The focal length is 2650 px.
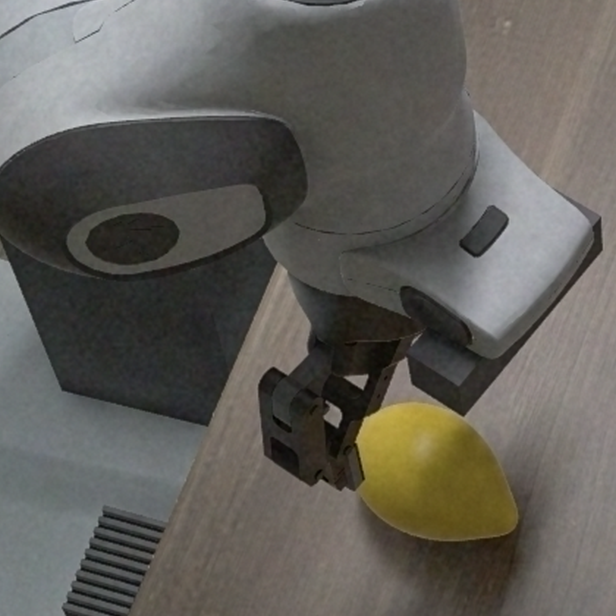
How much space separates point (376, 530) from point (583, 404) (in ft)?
0.39

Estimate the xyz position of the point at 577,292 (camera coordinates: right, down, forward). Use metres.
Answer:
(0.133, -0.008, 1.309)

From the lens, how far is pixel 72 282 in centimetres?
172.6

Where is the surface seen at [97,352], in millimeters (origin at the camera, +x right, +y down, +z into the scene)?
(-144, 31, 1809)

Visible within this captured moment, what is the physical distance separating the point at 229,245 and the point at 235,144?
0.161 ft

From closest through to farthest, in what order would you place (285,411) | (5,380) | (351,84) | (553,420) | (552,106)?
(351,84)
(285,411)
(553,420)
(552,106)
(5,380)

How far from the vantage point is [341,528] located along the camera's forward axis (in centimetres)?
126.0

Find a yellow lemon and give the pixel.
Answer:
[455, 493]

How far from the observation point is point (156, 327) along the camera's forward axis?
174.6 cm

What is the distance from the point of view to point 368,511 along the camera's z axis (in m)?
1.26

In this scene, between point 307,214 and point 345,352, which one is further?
point 345,352

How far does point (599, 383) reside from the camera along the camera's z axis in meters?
1.28

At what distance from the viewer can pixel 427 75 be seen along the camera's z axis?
0.90m

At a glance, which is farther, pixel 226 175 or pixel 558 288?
pixel 558 288

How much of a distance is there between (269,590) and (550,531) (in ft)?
0.44

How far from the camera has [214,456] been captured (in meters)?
1.29

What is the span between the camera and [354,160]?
0.92 m

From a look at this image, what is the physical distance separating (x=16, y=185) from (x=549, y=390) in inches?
17.66
